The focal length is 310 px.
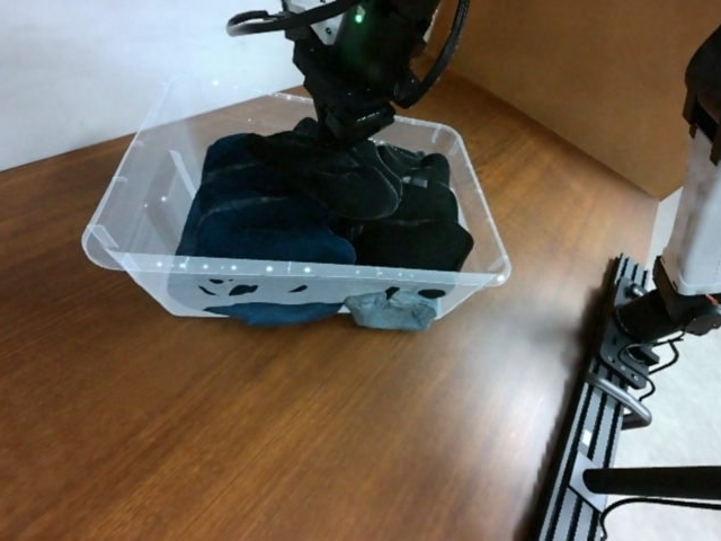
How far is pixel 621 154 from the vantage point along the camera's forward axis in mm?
774

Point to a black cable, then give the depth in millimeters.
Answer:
(671, 502), 250 millimeters

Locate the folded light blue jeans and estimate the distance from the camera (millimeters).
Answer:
(370, 313), 368 millimeters

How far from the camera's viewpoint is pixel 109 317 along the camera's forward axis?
1.160 ft

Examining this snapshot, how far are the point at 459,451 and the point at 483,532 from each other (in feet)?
0.239

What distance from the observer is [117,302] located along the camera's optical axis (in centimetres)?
36.3

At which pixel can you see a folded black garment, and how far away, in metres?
[326,176], 0.263 metres

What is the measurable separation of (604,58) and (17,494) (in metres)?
1.170

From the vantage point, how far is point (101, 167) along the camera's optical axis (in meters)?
0.460

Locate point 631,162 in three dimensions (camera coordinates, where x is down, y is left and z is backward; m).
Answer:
(-0.284, -0.718, -0.769)

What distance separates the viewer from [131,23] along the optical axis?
0.419m

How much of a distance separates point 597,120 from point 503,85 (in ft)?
0.890

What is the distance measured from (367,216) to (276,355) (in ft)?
0.637

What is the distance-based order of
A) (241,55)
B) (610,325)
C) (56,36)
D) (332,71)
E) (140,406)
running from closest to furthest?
(332,71), (140,406), (56,36), (610,325), (241,55)

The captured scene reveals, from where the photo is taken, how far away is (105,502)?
0.273 meters

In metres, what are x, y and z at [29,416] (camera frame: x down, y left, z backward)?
(0.128, 0.289, -0.296)

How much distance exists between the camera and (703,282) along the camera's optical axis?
1.030 feet

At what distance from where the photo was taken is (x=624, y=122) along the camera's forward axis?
733 mm

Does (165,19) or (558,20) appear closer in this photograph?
(165,19)

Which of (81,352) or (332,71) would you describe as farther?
(81,352)
